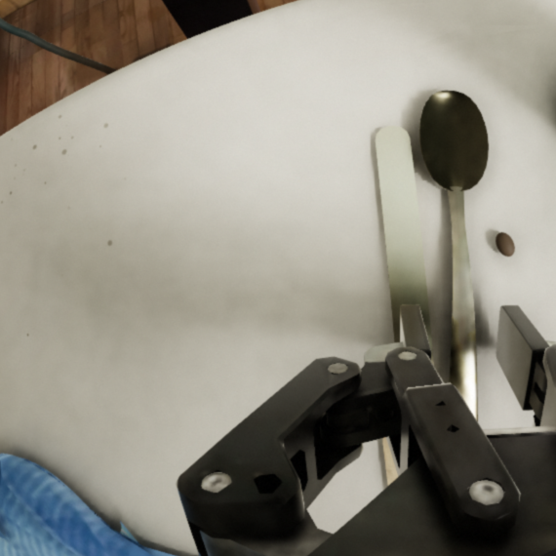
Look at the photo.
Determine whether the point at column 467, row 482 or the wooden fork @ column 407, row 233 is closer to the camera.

the point at column 467, row 482

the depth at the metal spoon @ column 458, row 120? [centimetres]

17.9 cm

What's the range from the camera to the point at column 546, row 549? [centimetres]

5.7 cm

